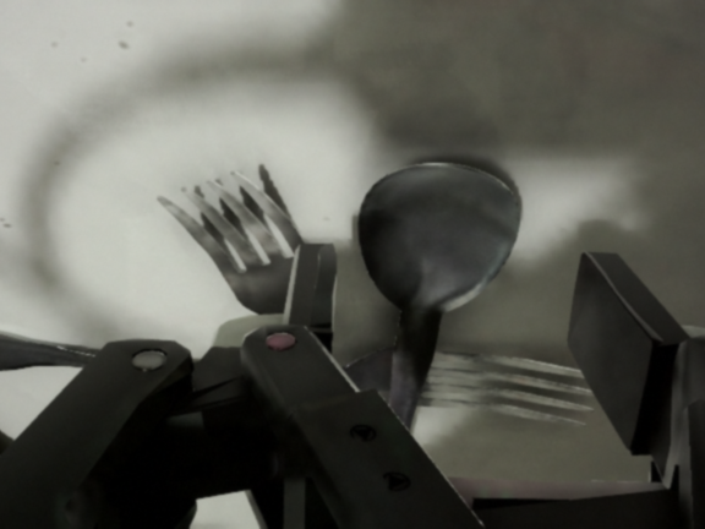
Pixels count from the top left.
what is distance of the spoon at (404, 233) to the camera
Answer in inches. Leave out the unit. 8.3
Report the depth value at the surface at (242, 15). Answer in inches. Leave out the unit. 6.8
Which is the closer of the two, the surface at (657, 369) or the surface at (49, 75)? surface at (657, 369)
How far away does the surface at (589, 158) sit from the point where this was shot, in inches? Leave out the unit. 7.8
